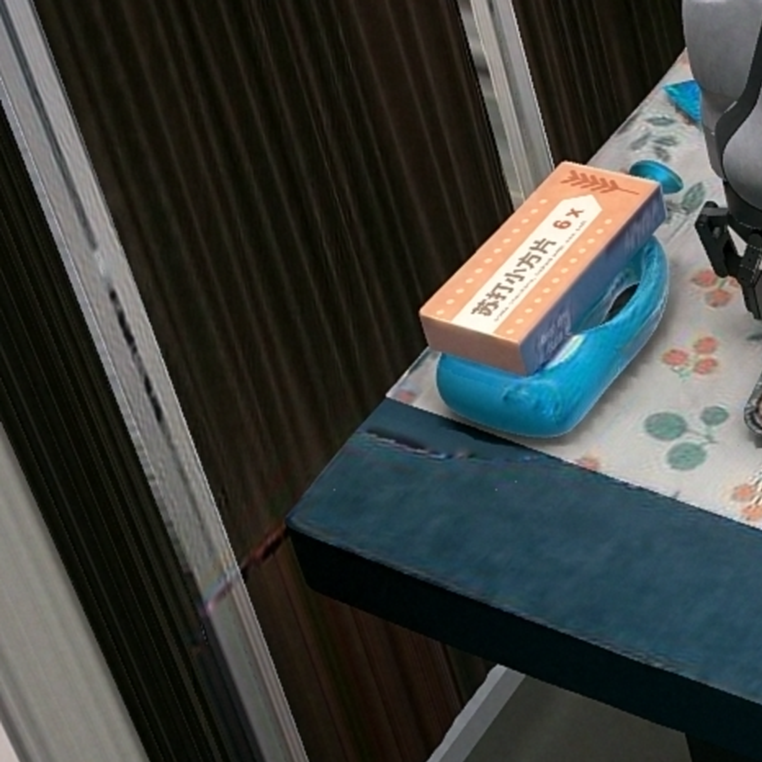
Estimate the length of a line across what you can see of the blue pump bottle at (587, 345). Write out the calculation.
Real size ≈ 19.2 cm
Opposite edges: (462, 416), (667, 301)
Size in the image = √((667 - 462)² + (416 - 301)²) = 235 px
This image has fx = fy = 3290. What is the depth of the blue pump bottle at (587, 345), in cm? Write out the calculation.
Depth = focal length × real size / size in the image = 3290 × 19.2 / 235 = 268.8 cm
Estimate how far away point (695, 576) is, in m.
2.46
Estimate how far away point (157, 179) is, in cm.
261.8
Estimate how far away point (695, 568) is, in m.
2.47
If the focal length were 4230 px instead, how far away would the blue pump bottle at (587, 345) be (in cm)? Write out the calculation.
Depth = focal length × real size / size in the image = 4230 × 19.2 / 235 = 345.6 cm
